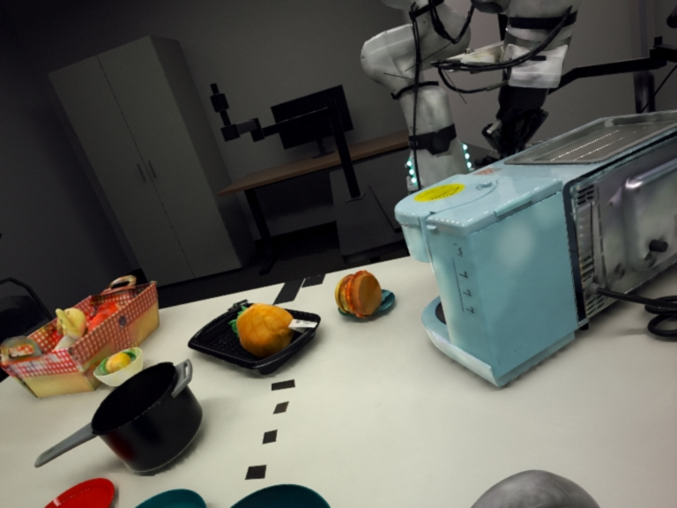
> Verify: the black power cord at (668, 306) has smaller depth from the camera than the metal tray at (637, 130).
Yes.
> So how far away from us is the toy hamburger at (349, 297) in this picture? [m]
Approximately 0.680 metres.
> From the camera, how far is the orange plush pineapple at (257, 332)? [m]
Approximately 0.649 metres.
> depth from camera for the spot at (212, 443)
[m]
Approximately 0.536 metres.
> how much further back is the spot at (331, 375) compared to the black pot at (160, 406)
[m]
Approximately 0.103 metres.
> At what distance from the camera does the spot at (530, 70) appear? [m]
Approximately 0.557 metres.
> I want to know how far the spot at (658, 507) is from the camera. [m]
Approximately 0.323 metres.
